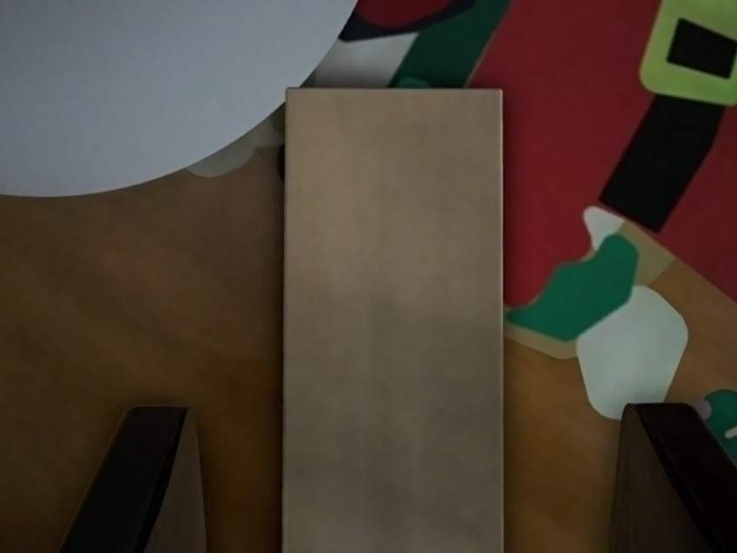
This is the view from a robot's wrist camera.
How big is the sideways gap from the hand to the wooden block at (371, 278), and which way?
0.4 centimeters to the left
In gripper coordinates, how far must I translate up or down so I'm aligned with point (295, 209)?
2.6 centimeters up
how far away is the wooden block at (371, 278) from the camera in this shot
9.9 centimeters
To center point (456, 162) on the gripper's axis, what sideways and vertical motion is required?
0.6 centimeters to the right; 3.1 centimeters up
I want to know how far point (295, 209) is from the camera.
10.0 centimeters
